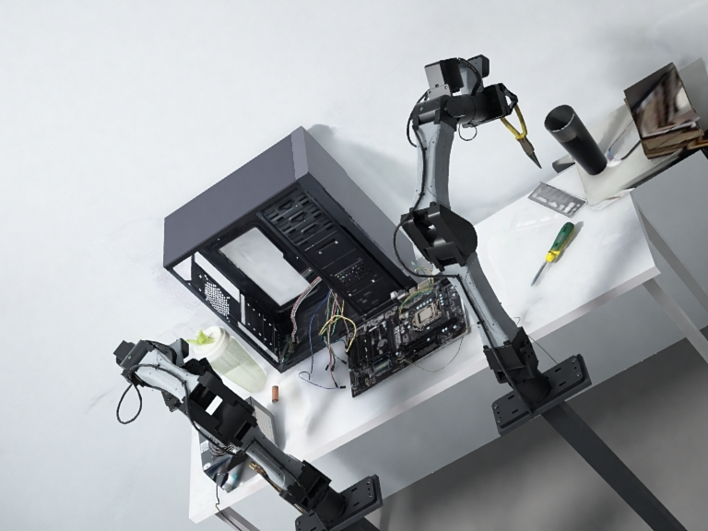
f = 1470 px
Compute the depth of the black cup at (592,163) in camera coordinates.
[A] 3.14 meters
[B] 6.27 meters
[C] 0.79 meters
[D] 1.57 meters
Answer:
A
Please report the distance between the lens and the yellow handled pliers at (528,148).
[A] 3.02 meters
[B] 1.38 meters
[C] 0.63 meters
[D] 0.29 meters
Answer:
A
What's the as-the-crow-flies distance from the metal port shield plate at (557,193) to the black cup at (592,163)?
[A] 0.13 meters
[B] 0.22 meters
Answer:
A
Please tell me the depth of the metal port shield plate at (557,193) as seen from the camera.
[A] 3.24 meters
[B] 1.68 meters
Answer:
A
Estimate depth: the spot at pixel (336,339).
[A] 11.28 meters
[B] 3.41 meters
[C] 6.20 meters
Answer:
B
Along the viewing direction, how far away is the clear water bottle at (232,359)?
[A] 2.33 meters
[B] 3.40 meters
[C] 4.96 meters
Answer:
B
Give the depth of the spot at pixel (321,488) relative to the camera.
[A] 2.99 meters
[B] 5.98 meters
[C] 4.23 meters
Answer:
A
